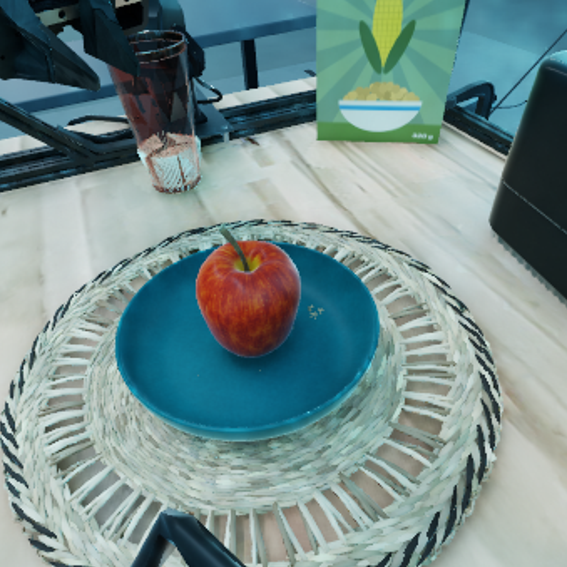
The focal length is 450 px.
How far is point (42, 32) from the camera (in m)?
0.297
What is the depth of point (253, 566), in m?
0.250
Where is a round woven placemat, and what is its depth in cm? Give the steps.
Pixel: (332, 450)
Endpoints: (8, 395), (498, 441)
Size in pixels = √((498 − 8)² + (441 − 395)²) = 492 px
True size ≈ 35.4 cm
Distance from the camera = focal length × true size / size in pixels = 450 × 35.4 / 492 = 32.4 cm
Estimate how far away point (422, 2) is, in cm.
49.9
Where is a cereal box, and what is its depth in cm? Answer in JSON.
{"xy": [405, 30], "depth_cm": 52.2}
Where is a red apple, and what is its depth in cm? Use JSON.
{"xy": [234, 286], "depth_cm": 28.8}
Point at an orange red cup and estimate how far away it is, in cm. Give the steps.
Pixel: (158, 131)
Endpoints: (127, 115), (193, 108)
Size in pixels = √((193 − 127)² + (115 − 108)²) = 66 px
True size ≈ 7.3 cm
Distance from the camera = focal length × true size / size in pixels = 450 × 7.3 / 66 = 49.8 cm
